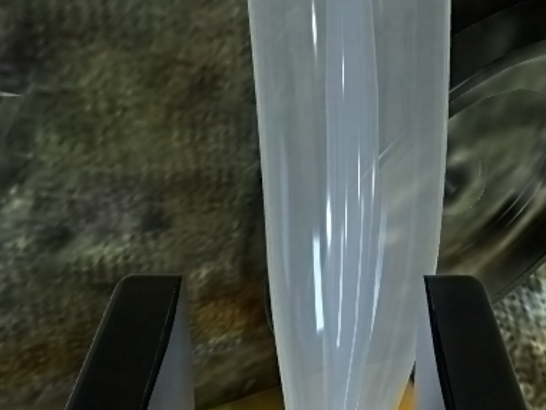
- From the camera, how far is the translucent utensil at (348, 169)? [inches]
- The camera is 3.2 in from the translucent utensil at (348, 169).
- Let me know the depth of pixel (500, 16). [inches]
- Close to 4.2 in.
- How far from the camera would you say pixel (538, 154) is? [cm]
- 15.1 cm or so.
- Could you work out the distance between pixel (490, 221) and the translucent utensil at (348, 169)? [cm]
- My estimate is 8.8 cm.
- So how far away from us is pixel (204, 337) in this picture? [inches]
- Roughly 5.7 in from the viewpoint.
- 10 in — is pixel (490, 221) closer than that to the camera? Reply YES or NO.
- YES.
